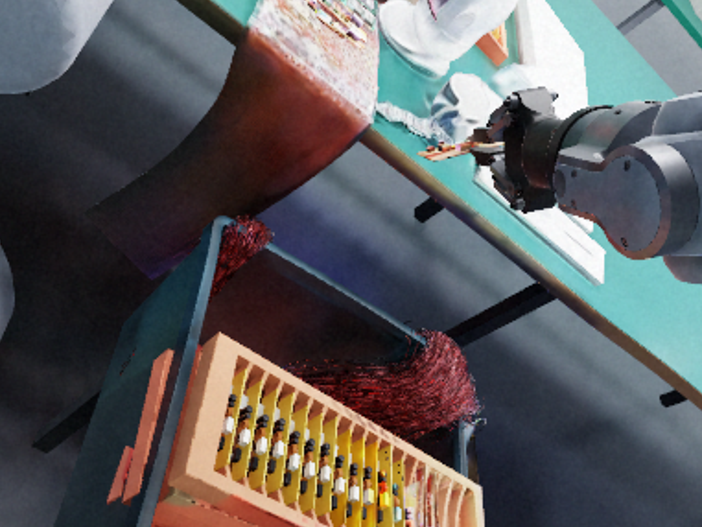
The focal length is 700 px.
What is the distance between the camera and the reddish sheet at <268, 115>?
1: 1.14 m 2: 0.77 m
2
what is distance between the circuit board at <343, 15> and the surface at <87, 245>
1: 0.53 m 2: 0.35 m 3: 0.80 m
3
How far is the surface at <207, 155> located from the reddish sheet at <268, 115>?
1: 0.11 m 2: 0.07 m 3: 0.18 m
1
